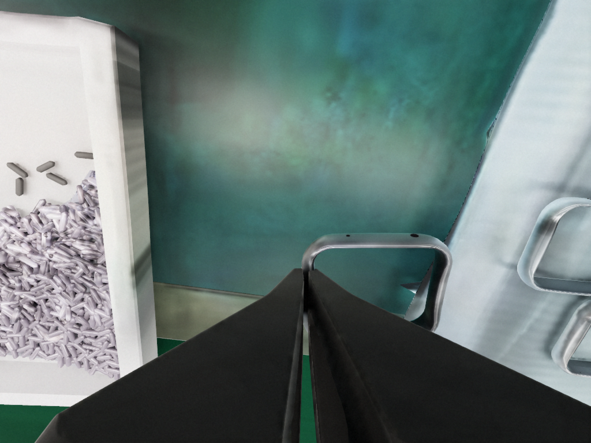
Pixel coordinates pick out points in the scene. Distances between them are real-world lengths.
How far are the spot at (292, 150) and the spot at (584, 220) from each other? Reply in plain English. distance from the spot at (292, 150) to the spot at (584, 220) is roughly 0.124 m
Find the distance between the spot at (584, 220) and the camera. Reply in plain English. The distance from the camera to the spot at (584, 220) is 0.122 m.
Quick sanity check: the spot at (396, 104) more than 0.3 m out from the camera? no
